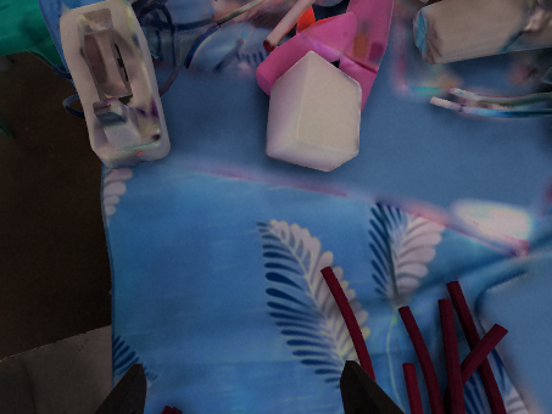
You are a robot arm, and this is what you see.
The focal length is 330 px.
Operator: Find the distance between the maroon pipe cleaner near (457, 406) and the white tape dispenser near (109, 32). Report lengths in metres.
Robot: 0.322 meters.
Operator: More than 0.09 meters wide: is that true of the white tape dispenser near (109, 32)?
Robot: No.
